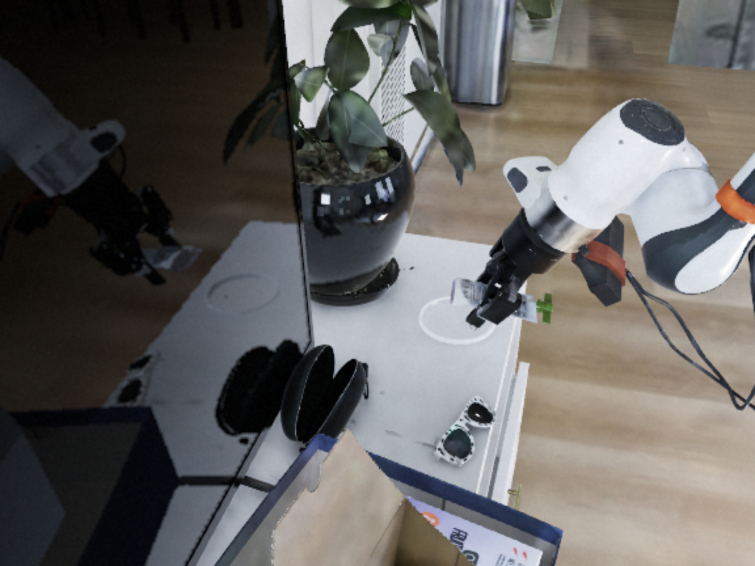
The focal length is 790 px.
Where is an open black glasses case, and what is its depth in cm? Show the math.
Location: (302, 413)
Edge pixels: (288, 381), (353, 413)
Apparent size = sqrt((353 - 288)^2 + (413 - 381)^2) = 72 px
Real size ≈ 9.1 cm
Distance = focal length * real size / apparent size = 790 * 9.1 / 72 = 99.8 cm
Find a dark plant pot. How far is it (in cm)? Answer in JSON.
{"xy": [350, 180], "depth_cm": 118.5}
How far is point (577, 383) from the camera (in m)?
2.008
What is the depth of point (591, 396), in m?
1.968
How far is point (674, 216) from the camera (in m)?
0.821
